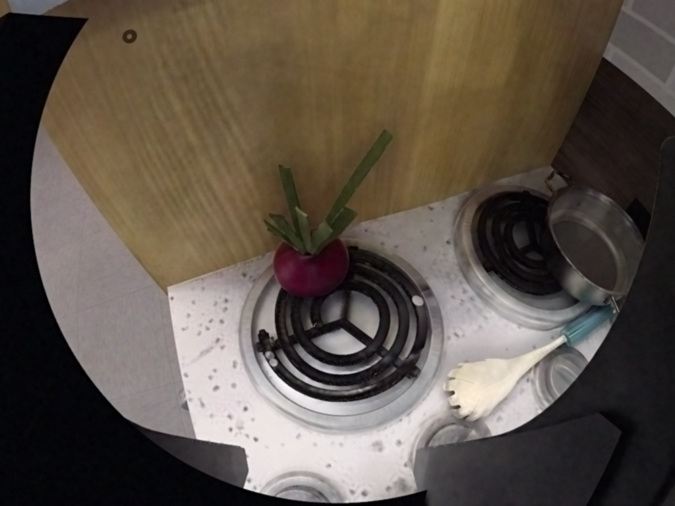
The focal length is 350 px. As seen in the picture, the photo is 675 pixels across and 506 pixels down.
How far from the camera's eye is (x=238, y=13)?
117 mm

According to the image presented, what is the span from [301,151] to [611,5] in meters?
0.267

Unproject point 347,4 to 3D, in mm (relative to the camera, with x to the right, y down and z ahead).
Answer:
(4, -112, 130)

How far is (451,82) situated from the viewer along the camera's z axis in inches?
7.31

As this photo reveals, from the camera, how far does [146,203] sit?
0.175 meters

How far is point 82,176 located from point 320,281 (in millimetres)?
147

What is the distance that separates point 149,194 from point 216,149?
46 mm

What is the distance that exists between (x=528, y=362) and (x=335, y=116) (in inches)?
7.43

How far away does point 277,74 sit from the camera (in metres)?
0.148

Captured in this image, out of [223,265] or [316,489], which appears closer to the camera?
[316,489]

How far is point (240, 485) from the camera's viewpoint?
92 millimetres

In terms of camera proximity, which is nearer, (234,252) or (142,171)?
(142,171)

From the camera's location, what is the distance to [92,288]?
0.912 m

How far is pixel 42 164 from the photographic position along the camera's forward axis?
1.287 m

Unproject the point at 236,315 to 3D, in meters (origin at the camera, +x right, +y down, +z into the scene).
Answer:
(-0.069, 0.043, 0.230)

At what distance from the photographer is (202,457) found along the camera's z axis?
70 mm

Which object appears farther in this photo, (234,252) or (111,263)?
(111,263)
